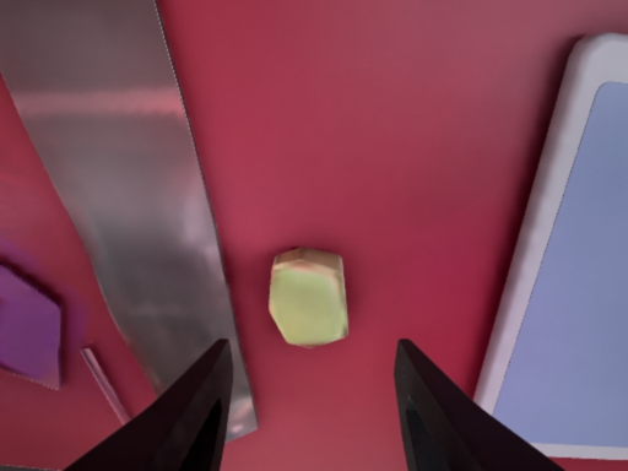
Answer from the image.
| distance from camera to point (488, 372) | 5.8 in |
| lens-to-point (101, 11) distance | 3.8 in |
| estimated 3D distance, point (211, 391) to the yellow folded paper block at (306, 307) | 1.9 in |
